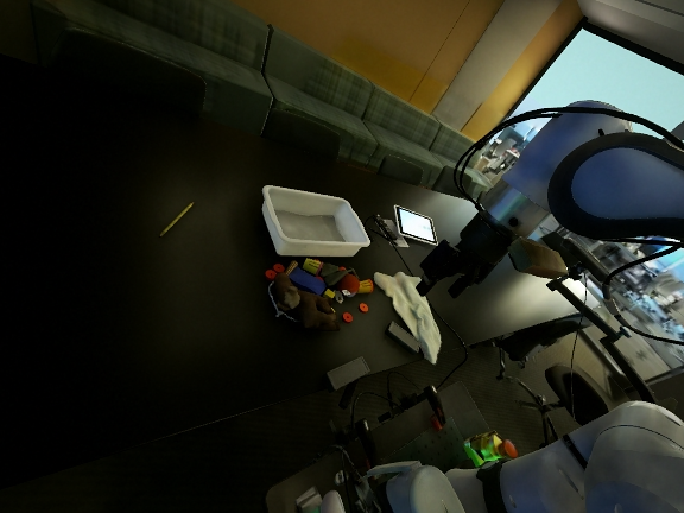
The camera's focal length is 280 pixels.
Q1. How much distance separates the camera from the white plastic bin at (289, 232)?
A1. Approximately 106.7cm

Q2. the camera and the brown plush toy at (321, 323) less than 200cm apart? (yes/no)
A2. Yes

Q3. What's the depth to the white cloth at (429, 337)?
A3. Approximately 95.1cm

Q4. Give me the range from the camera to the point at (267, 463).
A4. Approximately 120.1cm

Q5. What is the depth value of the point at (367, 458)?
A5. Approximately 54.1cm

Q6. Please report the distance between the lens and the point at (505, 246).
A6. Approximately 37.8cm

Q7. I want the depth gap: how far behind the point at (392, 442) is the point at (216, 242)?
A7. Approximately 29.8cm

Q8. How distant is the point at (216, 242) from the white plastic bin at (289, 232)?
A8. Approximately 25.0cm

